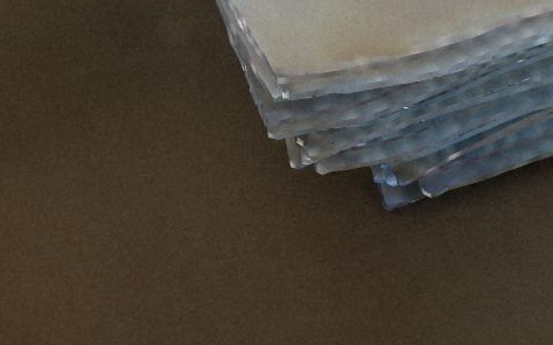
point 151,136 depth: 1.82 m
lens-to-point 499,240 distance: 1.78 m
point 338,153 z-depth: 1.76 m
point 140,29 observed depth: 1.85 m
lens-to-point 496,9 distance: 1.74 m
